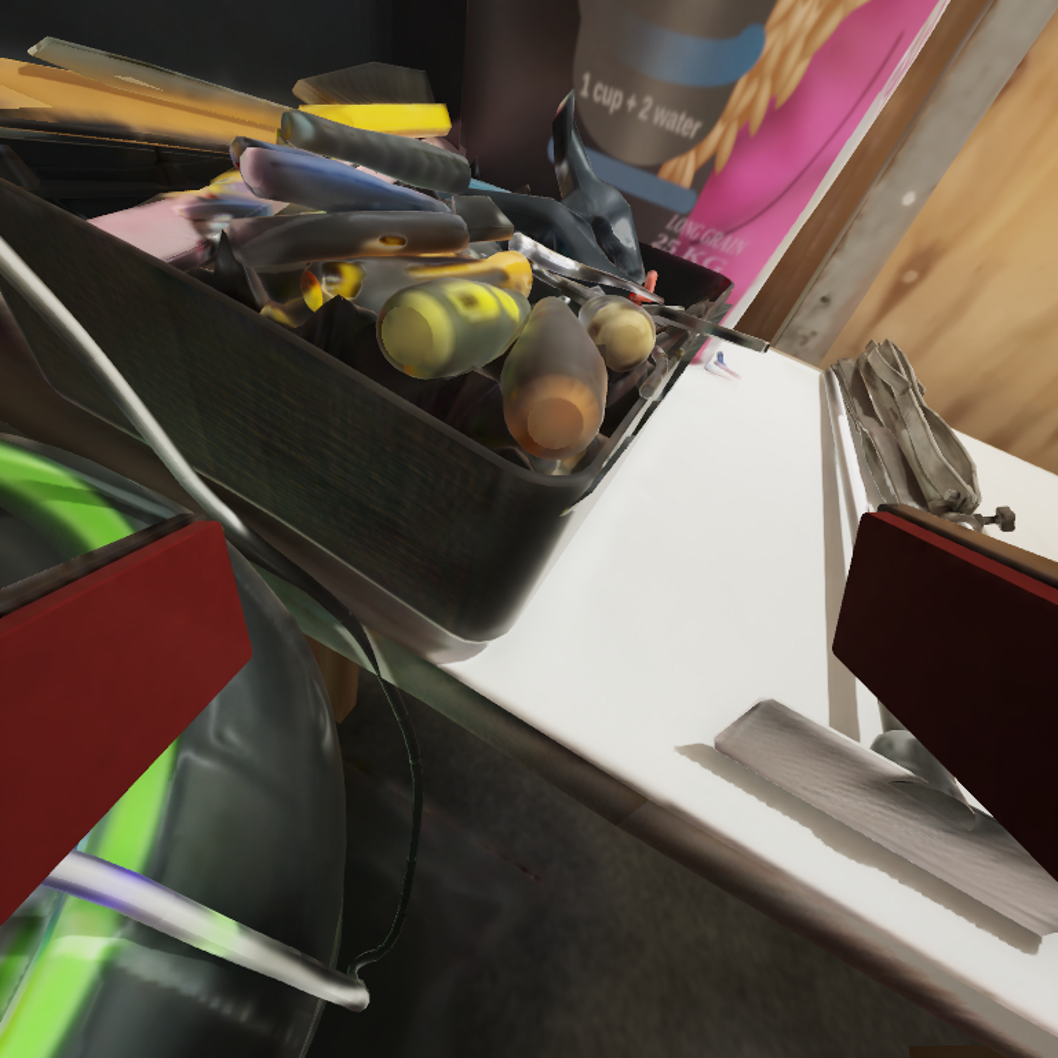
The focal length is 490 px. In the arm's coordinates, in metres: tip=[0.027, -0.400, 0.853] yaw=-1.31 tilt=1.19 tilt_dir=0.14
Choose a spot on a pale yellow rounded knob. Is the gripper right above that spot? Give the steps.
Pale yellow rounded knob: at (623, 318)
Spot straight below the gripper: (347, 1001)
Error right in the picture ≈ 0.040 m
Error up in the picture ≈ 0.158 m
Picture right, in the arm's axes = (cos(yaw), sin(yaw)) = (cos(-1.31), sin(-1.31)) = (0.258, -0.966)
Picture up, in the arm's axes = (-sin(yaw), cos(yaw)) = (0.966, 0.258)
Move = error right * picture right + error up * picture up = 0.040 * (0.258, -0.966) + 0.158 * (0.966, 0.258) = (0.163, 0.002) m
New position = tip + move = (0.027, -0.400) + (0.163, 0.002) = (0.190, -0.398) m
Length of the move = sqrt(0.163^2 + 0.002^2) = 0.163 m
Lined up (within 0.02 m)? 0.163 >= 0.02, so no
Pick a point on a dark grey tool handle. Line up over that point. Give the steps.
Dark grey tool handle: at (386, 150)
Spot straight below the gripper: (347, 1001)
Error right in the picture ≈ -0.082 m (measured parallel to the ground, though from here the point appears right of the landing spot)
Error up in the picture ≈ 0.268 m
Picture right, in the arm's axes = (cos(yaw), sin(yaw)) = (cos(-1.31), sin(-1.31)) = (0.258, -0.966)
Picture up, in the arm's axes = (-sin(yaw), cos(yaw)) = (0.966, 0.258)
Move = error right * picture right + error up * picture up = -0.082 * (0.258, -0.966) + 0.268 * (0.966, 0.258) = (0.238, 0.148) m
New position = tip + move = (0.027, -0.400) + (0.238, 0.148) = (0.265, -0.252) m
Length of the move = sqrt(0.238^2 + 0.148^2) = 0.280 m
Lined up before the move (within 0.02 m)? 0.280 >= 0.02, so no
